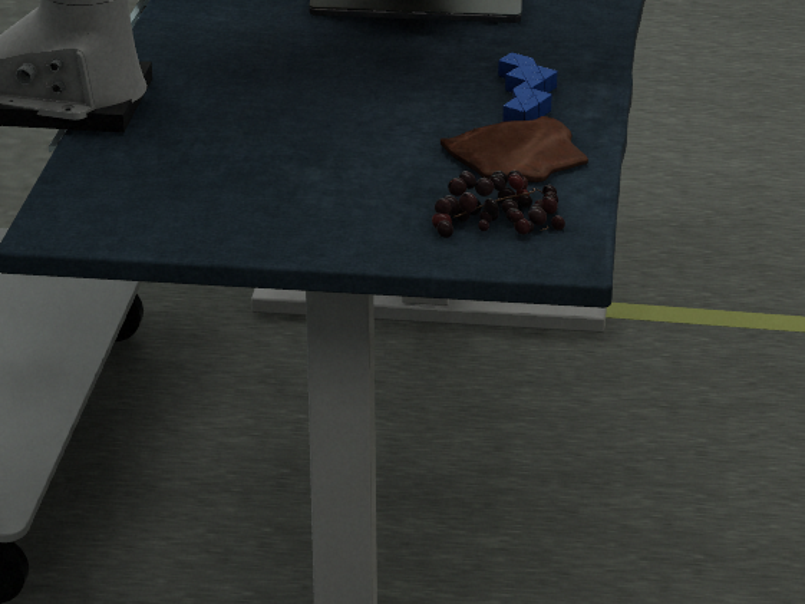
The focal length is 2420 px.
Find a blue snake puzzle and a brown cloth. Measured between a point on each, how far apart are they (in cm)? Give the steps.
Blue snake puzzle: at (535, 85), depth ≈ 319.9 cm
Brown cloth: at (484, 144), depth ≈ 305.1 cm
Gap across the image ≈ 10.8 cm
Depth gap = 319.9 − 305.1 = 14.8 cm
Straight-line distance = √(gap across the image² + depth gap²) = √(10.8² + 14.8²) = 18.3 cm
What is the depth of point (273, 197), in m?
2.946
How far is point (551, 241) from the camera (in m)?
2.863
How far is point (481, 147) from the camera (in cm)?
304.5
